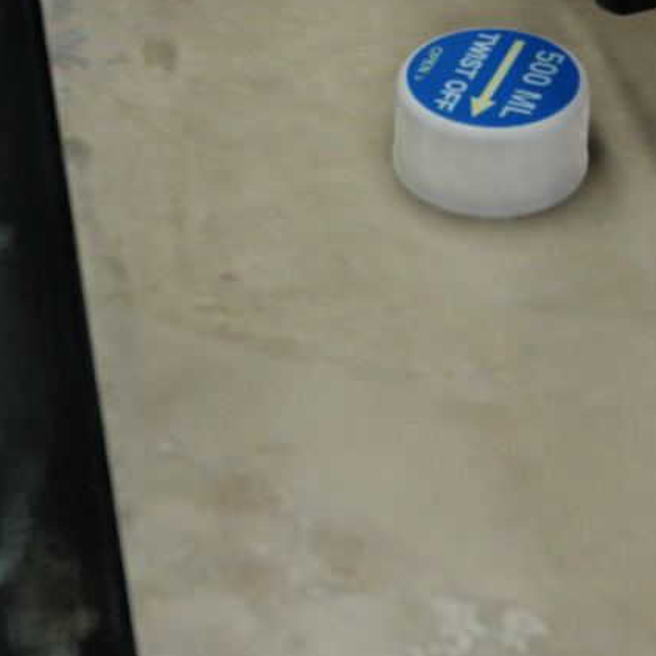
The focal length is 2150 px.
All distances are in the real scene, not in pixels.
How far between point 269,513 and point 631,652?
1.98 inches

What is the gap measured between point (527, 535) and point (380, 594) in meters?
0.021

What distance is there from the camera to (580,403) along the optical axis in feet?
0.960

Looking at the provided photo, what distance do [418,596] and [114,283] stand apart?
7.4 centimetres

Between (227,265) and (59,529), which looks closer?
(59,529)

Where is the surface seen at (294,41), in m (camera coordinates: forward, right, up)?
(0.360, -0.006, 0.048)

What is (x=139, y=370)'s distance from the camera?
0.299m

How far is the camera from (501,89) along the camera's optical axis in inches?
12.64

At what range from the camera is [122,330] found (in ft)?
1.002

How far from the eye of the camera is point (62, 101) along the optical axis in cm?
34.8

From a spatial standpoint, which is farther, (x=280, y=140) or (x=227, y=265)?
(x=280, y=140)

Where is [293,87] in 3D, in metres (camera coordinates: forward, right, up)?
(0.350, -0.006, 0.039)

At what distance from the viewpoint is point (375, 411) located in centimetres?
29.2

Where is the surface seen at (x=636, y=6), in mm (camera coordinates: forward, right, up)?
(294, 42, 44)

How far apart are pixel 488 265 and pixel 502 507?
49 mm

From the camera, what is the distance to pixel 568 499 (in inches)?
10.98

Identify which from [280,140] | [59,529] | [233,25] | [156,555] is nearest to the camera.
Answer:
[156,555]

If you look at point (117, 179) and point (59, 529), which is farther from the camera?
point (117, 179)

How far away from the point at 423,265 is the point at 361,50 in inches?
2.24

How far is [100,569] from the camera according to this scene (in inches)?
11.44

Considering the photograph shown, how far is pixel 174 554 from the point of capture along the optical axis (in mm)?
273

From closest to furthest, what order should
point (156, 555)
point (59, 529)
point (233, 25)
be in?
point (156, 555)
point (59, 529)
point (233, 25)

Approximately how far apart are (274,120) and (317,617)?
0.344 feet
